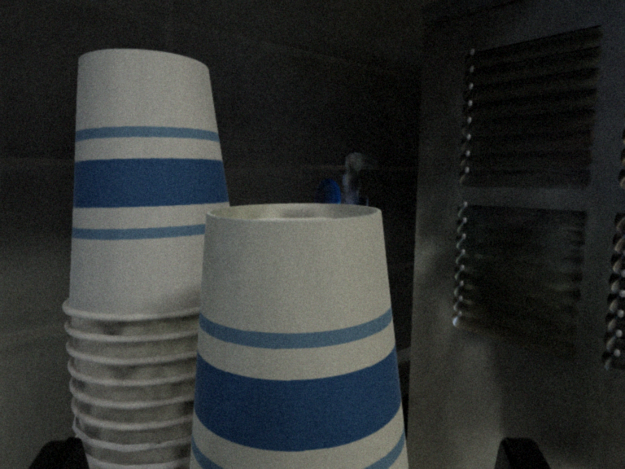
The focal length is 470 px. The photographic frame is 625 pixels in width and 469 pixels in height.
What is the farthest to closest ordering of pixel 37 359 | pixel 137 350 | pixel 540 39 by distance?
pixel 540 39 > pixel 37 359 > pixel 137 350

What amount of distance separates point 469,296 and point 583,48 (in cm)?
19.4

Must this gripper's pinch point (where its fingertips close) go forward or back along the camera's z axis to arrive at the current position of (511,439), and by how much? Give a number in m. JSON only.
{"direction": "back", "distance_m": 0.019}

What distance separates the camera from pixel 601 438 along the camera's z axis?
1.023 feet

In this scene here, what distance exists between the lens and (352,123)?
17.75 inches

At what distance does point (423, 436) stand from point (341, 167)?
0.853ft

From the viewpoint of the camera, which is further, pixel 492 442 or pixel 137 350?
pixel 492 442

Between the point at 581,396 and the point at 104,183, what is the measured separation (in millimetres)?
326

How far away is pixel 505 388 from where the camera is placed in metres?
0.362

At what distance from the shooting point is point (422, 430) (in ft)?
1.402

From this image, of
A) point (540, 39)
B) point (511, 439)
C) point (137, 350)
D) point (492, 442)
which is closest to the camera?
point (511, 439)

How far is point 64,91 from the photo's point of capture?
290mm

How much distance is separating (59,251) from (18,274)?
26mm

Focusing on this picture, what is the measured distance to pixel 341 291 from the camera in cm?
13.5

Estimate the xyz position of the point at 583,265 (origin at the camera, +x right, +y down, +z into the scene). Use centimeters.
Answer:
(18.1, 2.0, 31.3)

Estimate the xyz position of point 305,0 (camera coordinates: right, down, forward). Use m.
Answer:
(-0.006, -0.200, 0.401)

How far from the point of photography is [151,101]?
20.0 centimetres

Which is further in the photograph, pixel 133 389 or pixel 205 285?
pixel 133 389

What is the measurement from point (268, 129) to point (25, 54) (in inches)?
6.93

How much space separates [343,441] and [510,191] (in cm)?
26.9

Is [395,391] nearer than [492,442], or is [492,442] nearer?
[395,391]

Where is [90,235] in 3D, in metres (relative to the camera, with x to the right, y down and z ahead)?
(-0.095, 0.001, 0.201)

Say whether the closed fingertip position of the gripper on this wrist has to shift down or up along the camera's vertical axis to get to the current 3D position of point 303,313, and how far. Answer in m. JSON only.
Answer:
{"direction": "up", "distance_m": 0.023}

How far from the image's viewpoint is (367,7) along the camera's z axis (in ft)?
1.472

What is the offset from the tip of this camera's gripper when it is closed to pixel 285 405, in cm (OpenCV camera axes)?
(-0.3, 0.3, 2.0)

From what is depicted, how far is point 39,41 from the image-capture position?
0.915 ft

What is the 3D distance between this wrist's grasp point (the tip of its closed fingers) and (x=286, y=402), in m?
0.020
